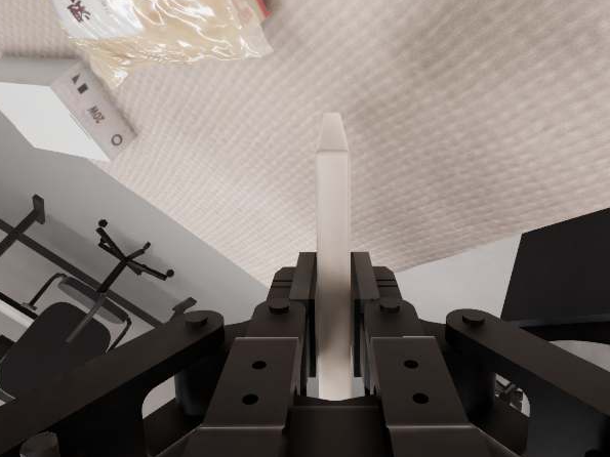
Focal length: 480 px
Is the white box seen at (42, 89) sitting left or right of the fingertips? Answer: left
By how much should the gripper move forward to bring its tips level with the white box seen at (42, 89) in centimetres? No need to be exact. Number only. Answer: 28
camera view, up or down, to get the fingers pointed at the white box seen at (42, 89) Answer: up
